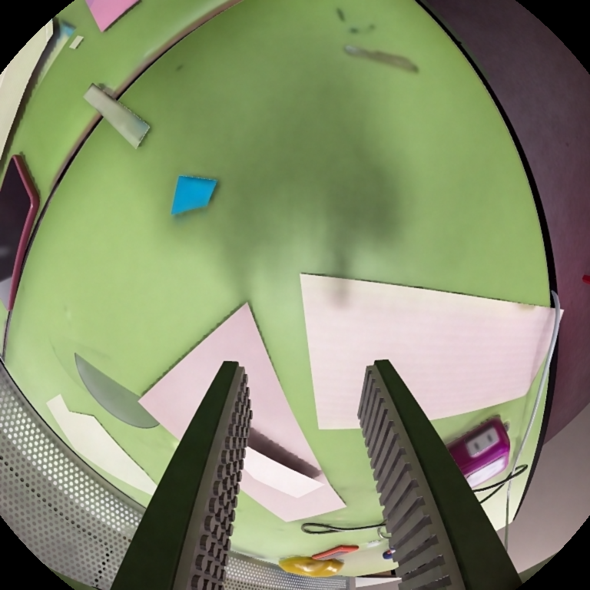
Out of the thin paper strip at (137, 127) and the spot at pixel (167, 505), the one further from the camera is the thin paper strip at (137, 127).
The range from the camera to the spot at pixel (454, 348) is 0.127 metres.
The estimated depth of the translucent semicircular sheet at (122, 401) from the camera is 0.164 metres.
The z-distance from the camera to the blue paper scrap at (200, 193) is 0.102 metres.
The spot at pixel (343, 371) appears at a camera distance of 0.135 metres.
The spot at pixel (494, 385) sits 0.139 metres from the camera.
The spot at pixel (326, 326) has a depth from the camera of 0.125 metres.
